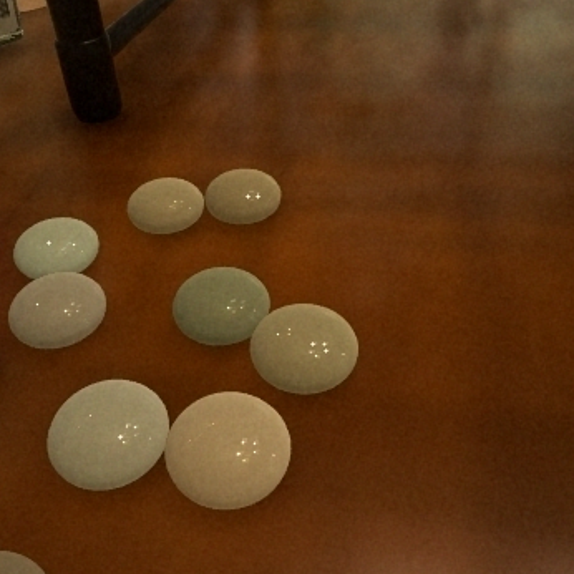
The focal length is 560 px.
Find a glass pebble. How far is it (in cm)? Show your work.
Position in the image: (321, 344)
Opposite edges: (250, 349), (357, 349)
Apparent span = 357 - 250 = 107 px
Actual span ≈ 1.8 cm
Depth = focal length * actual span / apparent span = 560 * 1.8 / 107 = 9.4 cm
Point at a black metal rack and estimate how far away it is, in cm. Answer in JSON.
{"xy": [87, 78], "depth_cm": 17.5}
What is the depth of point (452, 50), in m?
0.21
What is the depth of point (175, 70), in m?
0.22
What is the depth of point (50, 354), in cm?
10.7
